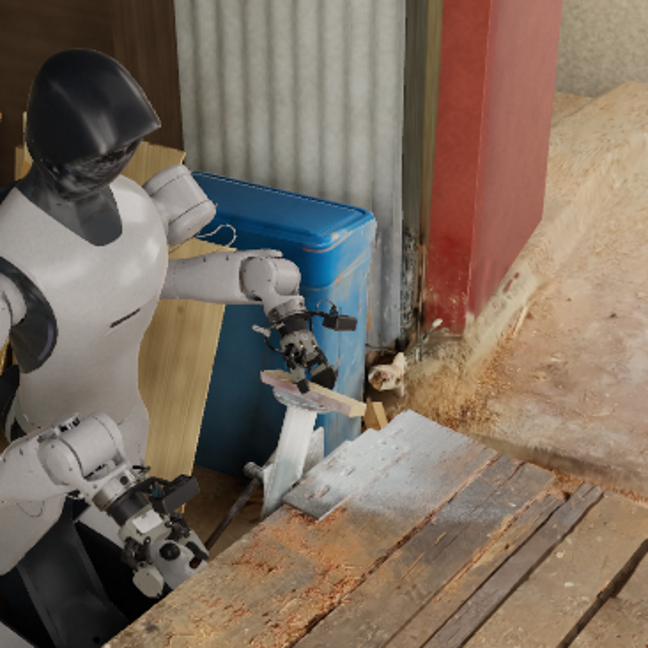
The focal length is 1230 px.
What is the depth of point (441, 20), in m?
3.287
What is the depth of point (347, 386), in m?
3.444
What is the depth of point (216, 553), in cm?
331.2
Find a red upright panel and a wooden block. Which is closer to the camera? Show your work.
Red upright panel: at (484, 64), depth ≈ 335.9 cm
Wooden block: at (328, 397), depth ≈ 235.3 cm
Compare the depths: 235.3 < 335.9
Closer to the camera: wooden block
